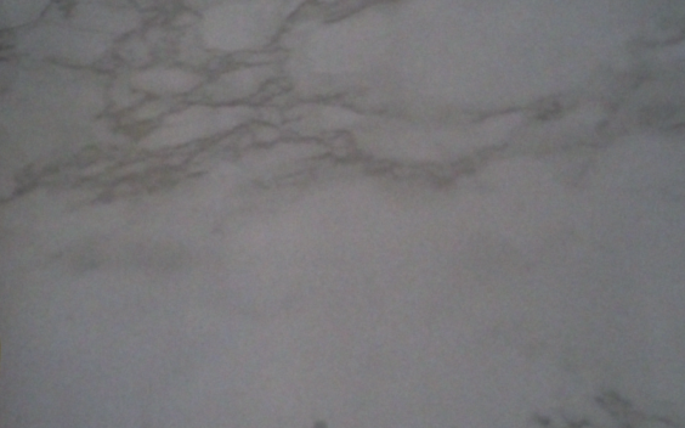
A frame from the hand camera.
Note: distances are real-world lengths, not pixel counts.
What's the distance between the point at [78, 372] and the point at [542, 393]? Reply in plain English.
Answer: ~14.4 centimeters
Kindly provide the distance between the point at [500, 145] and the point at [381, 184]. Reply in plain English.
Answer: Estimated: 4.3 centimeters.
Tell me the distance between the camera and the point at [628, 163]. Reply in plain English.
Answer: I'd estimate 27.7 centimeters.
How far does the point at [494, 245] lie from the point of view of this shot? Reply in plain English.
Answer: I'd estimate 27.1 centimeters.
